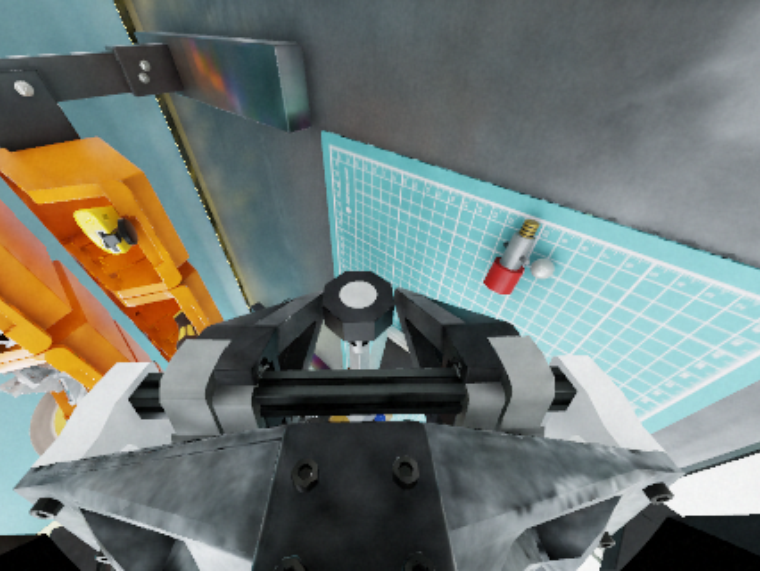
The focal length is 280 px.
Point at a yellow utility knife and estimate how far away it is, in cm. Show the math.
Location: (106, 216)
Edges: (88, 208), (128, 248)
Apparent span = √((128 − 88)² + (248 − 208)²) = 57 px
Physical span ≈ 3.9 cm
Depth = focal length × physical span / apparent span = 280 × 3.9 / 57 = 19.2 cm
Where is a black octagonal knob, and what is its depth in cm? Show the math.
Location: (357, 318)
Edges: (325, 320), (392, 320)
Apparent span = 392 − 325 = 67 px
Physical span ≈ 3.6 cm
Depth = focal length × physical span / apparent span = 280 × 3.6 / 67 = 15.0 cm
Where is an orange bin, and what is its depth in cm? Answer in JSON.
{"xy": [20, 297], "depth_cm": 20.9}
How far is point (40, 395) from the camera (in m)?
0.529
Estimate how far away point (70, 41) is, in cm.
36.0
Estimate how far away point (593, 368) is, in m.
0.087
